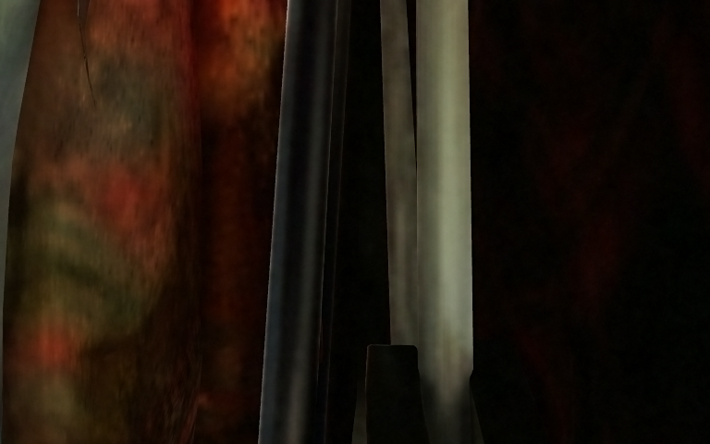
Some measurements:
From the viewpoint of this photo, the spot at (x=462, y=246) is 102 mm away.
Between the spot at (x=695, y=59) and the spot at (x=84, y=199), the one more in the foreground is the spot at (x=84, y=199).
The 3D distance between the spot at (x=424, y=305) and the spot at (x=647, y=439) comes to 57 mm.
